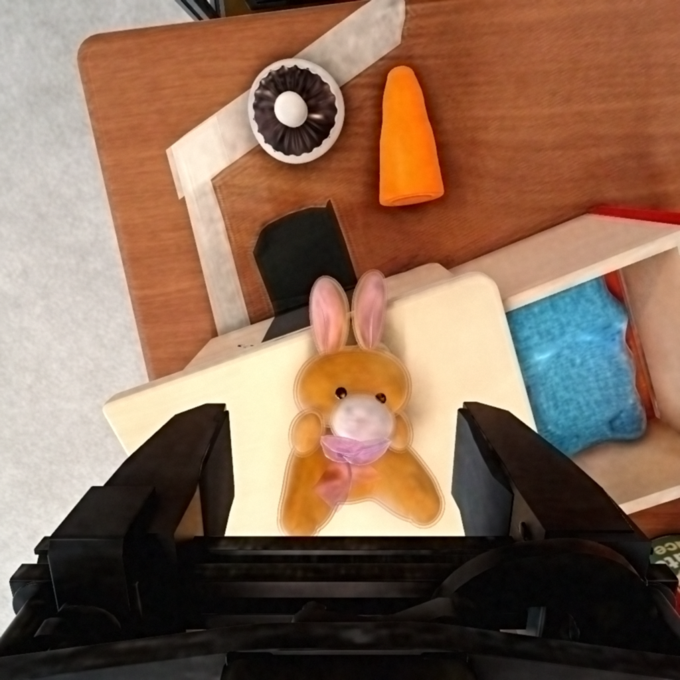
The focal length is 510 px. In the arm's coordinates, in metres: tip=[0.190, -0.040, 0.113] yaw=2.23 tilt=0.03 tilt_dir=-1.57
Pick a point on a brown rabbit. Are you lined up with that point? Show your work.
Brown rabbit: at (342, 427)
Going straight down, the gripper lands at: (345, 382)
Offset right in the picture ≈ -0.001 m
Offset up in the picture ≈ -0.011 m
Picture right, in the arm's axes = (cos(yaw), sin(yaw)) = (cos(2.23), sin(2.23)) = (-0.612, 0.790)
Picture up, in the arm's axes = (-sin(yaw), cos(yaw)) = (-0.790, -0.612)
Move = offset right × picture right + offset up × picture up = -0.001 × (-0.612, 0.790) + (-0.011) × (-0.790, -0.612) = (0.009, 0.006) m
Target = tip + move = (0.190, -0.040) + (0.009, 0.006) = (0.199, -0.034) m
Length of the move = √(0.009² + 0.006²) = 0.011 m
Lined up (within 0.02 m)? 0.011 < 0.02, so yes
